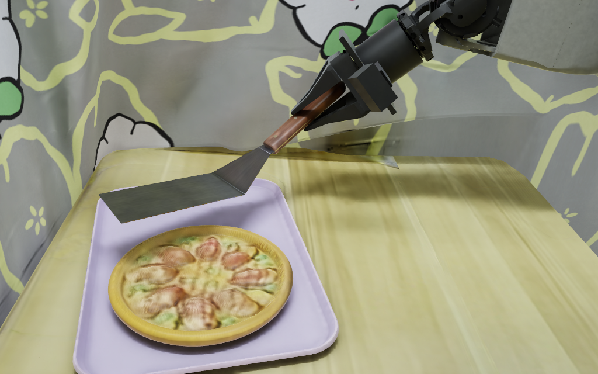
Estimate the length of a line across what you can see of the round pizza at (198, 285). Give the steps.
Physical span ≈ 16.7 cm
Endpoints: (108, 285), (292, 285)
Apparent span = 292 − 108 = 184 px
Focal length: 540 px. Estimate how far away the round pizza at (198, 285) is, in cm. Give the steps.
Distance = focal length × physical span ÷ apparent span = 540 × 16.7 ÷ 184 = 49.0 cm
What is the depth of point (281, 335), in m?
0.472
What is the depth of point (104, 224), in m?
0.610
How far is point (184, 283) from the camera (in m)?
0.506
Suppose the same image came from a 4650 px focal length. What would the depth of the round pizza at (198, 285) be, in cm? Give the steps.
Distance = focal length × physical span ÷ apparent span = 4650 × 16.7 ÷ 184 = 422.0 cm
